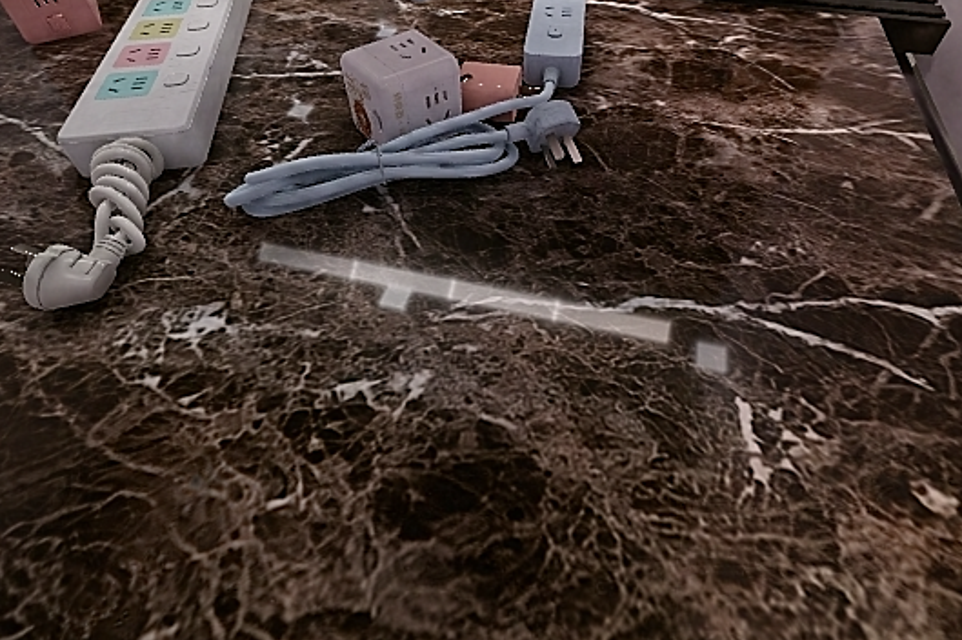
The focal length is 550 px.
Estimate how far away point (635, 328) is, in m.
0.278
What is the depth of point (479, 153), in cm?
34.2
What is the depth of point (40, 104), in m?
0.416
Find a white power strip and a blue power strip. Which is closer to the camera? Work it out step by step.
White power strip: at (155, 66), depth ≈ 39.1 cm
Blue power strip: at (561, 120), depth ≈ 34.6 cm
Depths: 34.6 < 39.1
Answer: blue power strip
